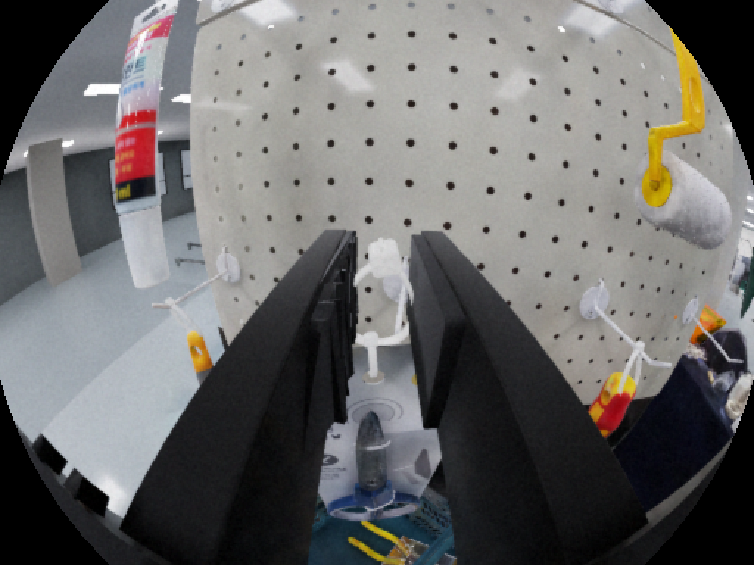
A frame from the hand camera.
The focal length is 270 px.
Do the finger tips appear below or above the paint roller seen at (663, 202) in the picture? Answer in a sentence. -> The finger tips appear below the paint roller seen at (663, 202) in the picture.
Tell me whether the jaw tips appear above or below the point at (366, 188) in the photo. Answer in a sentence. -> In the photo, the jaw tips are below the point at (366, 188).
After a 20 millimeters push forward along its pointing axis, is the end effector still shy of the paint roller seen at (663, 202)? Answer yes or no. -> No.
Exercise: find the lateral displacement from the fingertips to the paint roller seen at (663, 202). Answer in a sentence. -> The side-to-side move that centers the gripper on the paint roller seen at (663, 202) is 14.1 centimeters to the right.
